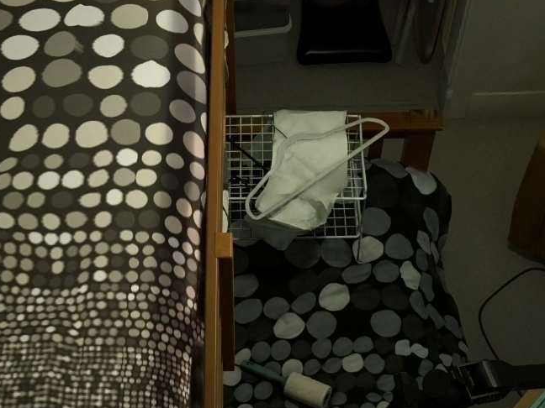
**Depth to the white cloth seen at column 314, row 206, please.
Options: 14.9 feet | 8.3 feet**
8.3 feet

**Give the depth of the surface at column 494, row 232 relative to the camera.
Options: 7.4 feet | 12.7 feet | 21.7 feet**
12.7 feet

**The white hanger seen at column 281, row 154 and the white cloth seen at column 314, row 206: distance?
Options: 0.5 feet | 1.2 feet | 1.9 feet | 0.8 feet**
0.5 feet

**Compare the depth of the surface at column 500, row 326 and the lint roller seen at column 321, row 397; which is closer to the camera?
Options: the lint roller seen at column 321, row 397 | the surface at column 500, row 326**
the lint roller seen at column 321, row 397

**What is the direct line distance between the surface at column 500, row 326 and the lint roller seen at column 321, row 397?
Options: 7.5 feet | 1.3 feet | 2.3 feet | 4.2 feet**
4.2 feet

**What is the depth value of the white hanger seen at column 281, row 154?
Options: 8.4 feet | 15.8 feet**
8.4 feet

